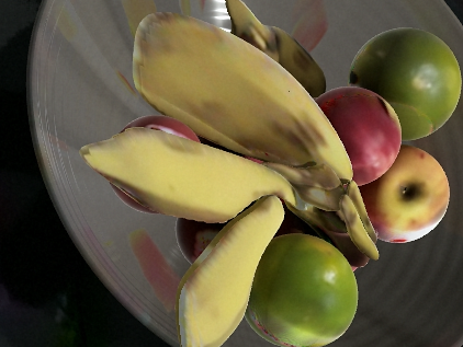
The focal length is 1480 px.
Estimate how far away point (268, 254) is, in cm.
89.8
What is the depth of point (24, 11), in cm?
98.9
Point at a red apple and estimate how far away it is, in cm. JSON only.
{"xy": [364, 142], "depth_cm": 93.1}
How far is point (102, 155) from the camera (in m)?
0.877
